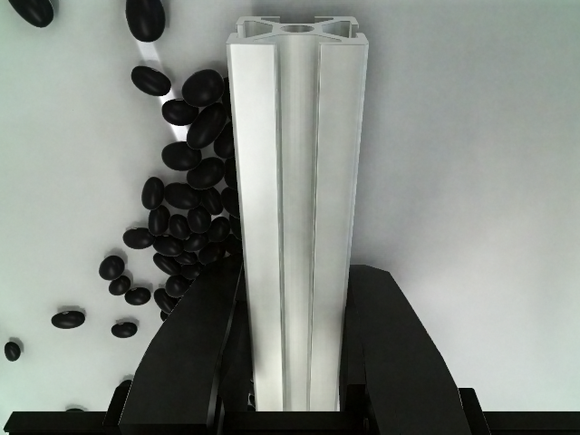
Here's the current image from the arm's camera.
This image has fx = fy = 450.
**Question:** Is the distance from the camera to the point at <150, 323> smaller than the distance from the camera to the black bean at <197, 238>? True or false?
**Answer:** False.

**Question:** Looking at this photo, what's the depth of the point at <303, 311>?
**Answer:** ~99 millimetres.

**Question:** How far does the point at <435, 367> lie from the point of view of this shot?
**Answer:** ~78 millimetres.

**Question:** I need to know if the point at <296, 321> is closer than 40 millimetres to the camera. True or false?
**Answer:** False.

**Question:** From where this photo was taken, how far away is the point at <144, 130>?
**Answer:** ~97 millimetres.

